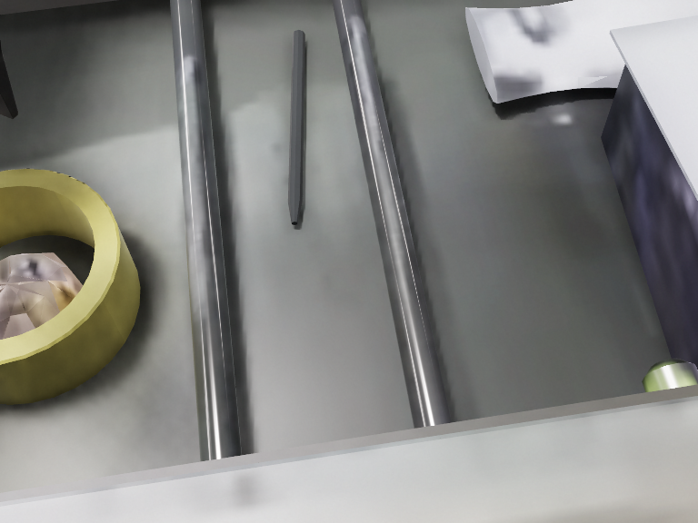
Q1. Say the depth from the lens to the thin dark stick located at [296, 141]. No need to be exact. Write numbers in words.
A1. forty-six centimetres

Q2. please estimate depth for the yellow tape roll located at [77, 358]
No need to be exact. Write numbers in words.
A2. thirty-eight centimetres

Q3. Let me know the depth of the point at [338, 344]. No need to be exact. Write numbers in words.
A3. forty centimetres

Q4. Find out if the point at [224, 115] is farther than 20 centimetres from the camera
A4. yes

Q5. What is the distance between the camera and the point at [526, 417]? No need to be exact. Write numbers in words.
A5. twenty-seven centimetres

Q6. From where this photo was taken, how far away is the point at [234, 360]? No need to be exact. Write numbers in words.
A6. forty centimetres

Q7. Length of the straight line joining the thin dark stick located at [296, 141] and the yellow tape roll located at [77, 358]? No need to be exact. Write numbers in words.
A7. fifteen centimetres

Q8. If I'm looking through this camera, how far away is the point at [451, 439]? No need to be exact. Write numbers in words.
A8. twenty-six centimetres

